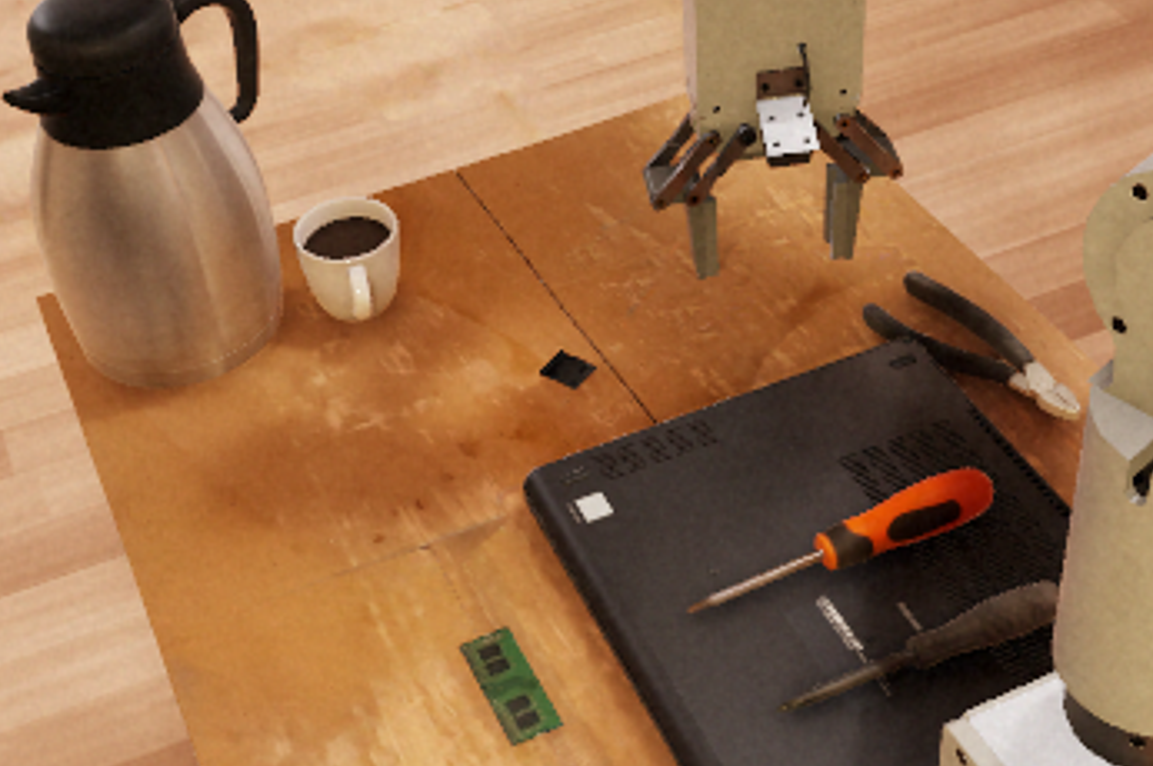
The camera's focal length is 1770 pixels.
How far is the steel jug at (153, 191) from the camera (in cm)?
103.9
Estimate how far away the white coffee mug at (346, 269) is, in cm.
117.0
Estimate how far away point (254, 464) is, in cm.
104.2
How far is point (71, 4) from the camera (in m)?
0.99
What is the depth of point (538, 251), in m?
1.17
